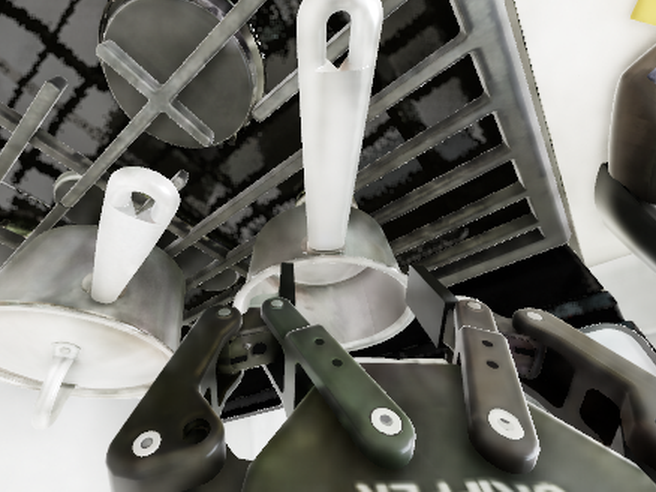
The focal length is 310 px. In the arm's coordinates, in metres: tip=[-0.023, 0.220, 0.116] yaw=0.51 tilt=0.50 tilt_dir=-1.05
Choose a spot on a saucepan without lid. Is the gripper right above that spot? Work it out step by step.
Saucepan without lid: pixel (354, 252)
Where the gripper would land: (340, 230)
Offset right in the image ≈ 0.016 m
Offset up in the image ≈ -0.034 m
Image right, in the arm's axes = (cos(yaw), sin(yaw)) = (cos(0.51), sin(0.51)) = (0.873, 0.488)
Image up, in the arm's axes = (-sin(yaw), cos(yaw)) = (-0.488, 0.873)
Move = offset right * image right + offset up * image up = 0.016 * (0.873, 0.488) + (-0.034) * (-0.488, 0.873) = (0.031, -0.022) m
Target = tip + move = (-0.023, 0.220) + (0.031, -0.022) = (0.008, 0.198) m
Distance to move = sqrt(0.031^2 + (-0.022)^2) = 0.038 m
Lined up (within 0.02 m)? 0.038 >= 0.02, so no
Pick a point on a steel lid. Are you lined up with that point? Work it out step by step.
Steel lid: pixel (44, 338)
Where the gripper would land: (340, 230)
Offset right in the image ≈ -0.215 m
Offset up in the image ≈ -0.096 m
Image right, in the arm's axes = (cos(yaw), sin(yaw)) = (cos(0.51), sin(0.51)) = (0.873, 0.488)
Image up, in the arm's axes = (-sin(yaw), cos(yaw)) = (-0.488, 0.873)
Move = offset right * image right + offset up * image up = -0.215 * (0.873, 0.488) + (-0.096) * (-0.488, 0.873) = (-0.141, -0.189) m
Target = tip + move = (-0.023, 0.220) + (-0.141, -0.189) = (-0.164, 0.031) m
Distance to move = sqrt((-0.141)^2 + (-0.189)^2) = 0.236 m
Lined up (within 0.02 m)? 0.236 >= 0.02, so no
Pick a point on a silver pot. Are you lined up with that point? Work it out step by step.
Silver pot: pixel (42, 272)
Where the gripper would land: (340, 230)
Offset right in the image ≈ -0.220 m
Offset up in the image ≈ -0.063 m
Image right, in the arm's axes = (cos(yaw), sin(yaw)) = (cos(0.51), sin(0.51)) = (0.873, 0.488)
Image up, in the arm's axes = (-sin(yaw), cos(yaw)) = (-0.488, 0.873)
Move = offset right * image right + offset up * image up = -0.220 * (0.873, 0.488) + (-0.063) * (-0.488, 0.873) = (-0.161, -0.162) m
Target = tip + move = (-0.023, 0.220) + (-0.161, -0.162) = (-0.184, 0.058) m
Distance to move = sqrt((-0.161)^2 + (-0.162)^2) = 0.228 m
Lined up (within 0.02 m)? 0.228 >= 0.02, so no
